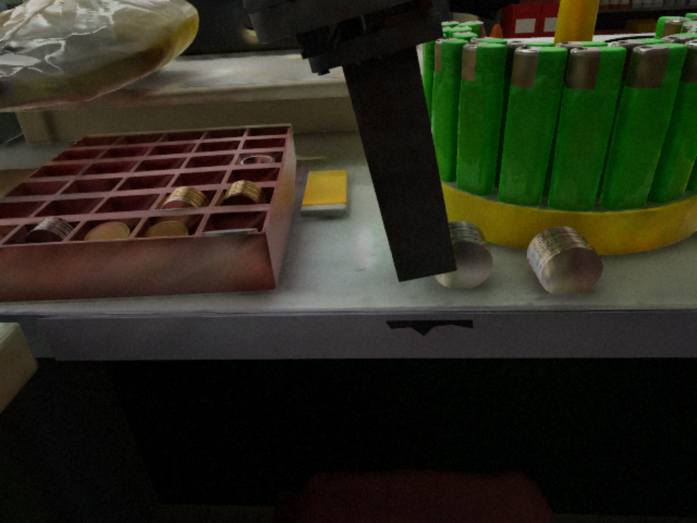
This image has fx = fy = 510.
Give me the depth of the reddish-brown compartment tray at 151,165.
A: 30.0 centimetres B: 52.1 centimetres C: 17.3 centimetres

A

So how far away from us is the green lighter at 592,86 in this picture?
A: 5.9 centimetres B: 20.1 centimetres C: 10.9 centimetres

B

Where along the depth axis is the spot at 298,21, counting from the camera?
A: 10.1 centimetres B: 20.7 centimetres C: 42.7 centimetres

A

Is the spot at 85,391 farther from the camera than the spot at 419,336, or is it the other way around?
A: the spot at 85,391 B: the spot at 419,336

A

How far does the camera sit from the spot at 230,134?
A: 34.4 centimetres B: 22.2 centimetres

A

